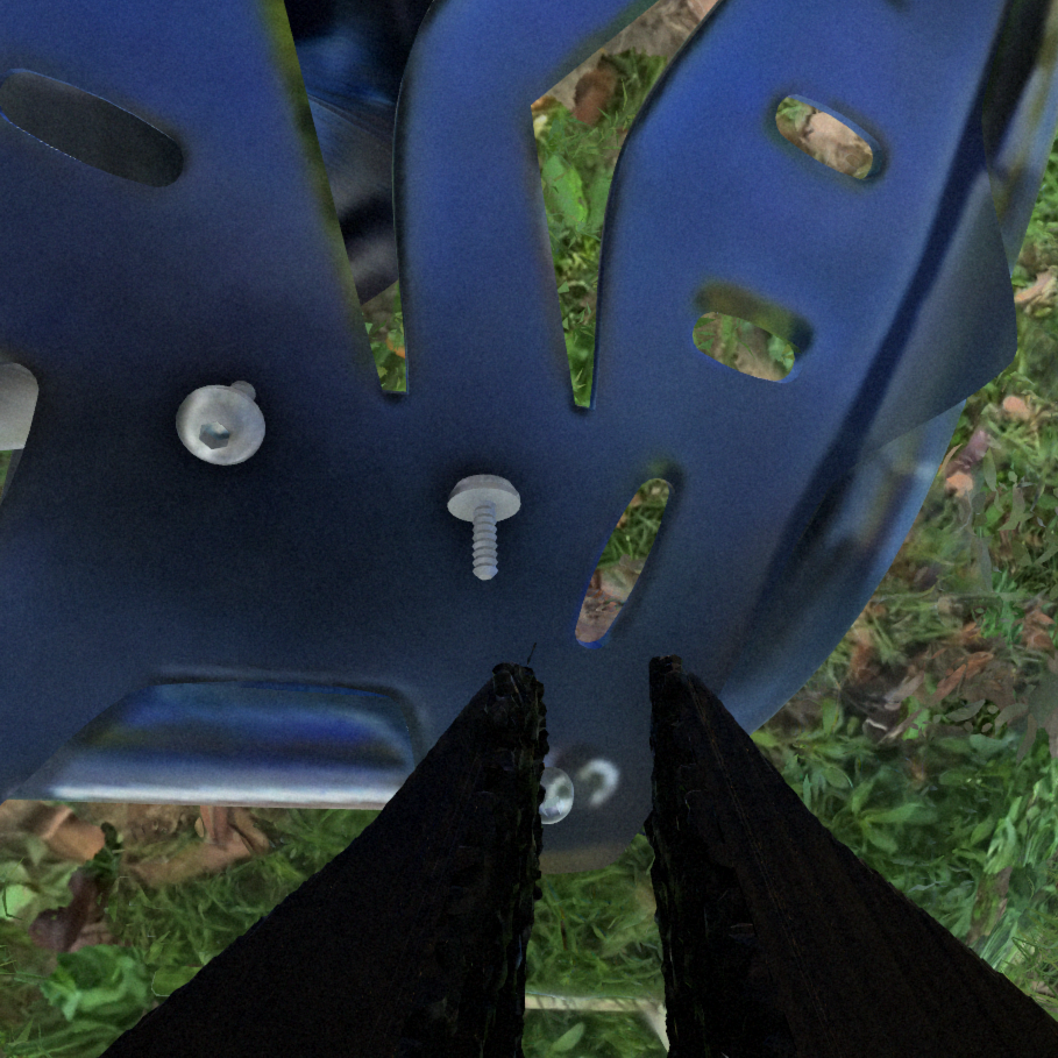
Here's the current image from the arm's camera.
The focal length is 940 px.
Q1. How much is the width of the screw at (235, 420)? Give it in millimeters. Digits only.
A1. 11

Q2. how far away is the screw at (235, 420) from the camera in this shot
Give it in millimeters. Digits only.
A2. 123

